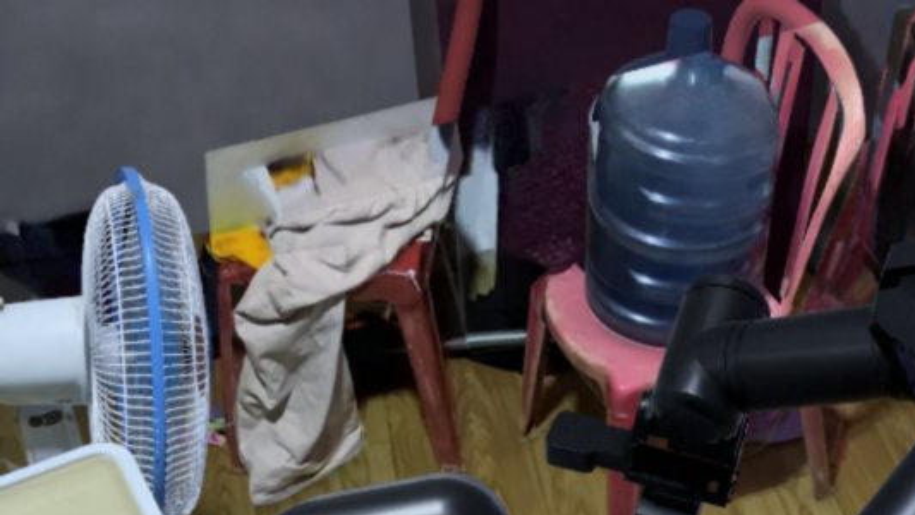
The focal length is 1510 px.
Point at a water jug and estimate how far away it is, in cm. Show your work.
Position in the image: (689, 179)
Opposite edges: (587, 175), (768, 181)
Apparent span = sqrt((768 - 587)^2 + (181 - 175)^2) = 181 px
Physical span: about 26.3 cm
Distance from the camera = focal length * physical span / apparent span = 1510 * 26.3 / 181 = 219.4 cm
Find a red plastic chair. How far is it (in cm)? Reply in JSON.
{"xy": [840, 100], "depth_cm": 202.5}
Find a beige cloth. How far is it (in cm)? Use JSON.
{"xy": [301, 409], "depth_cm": 260.5}
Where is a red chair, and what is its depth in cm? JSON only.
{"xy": [409, 261], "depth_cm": 245.1}
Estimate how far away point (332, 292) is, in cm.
240.5
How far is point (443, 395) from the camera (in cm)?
262.5
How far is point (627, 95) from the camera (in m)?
2.129
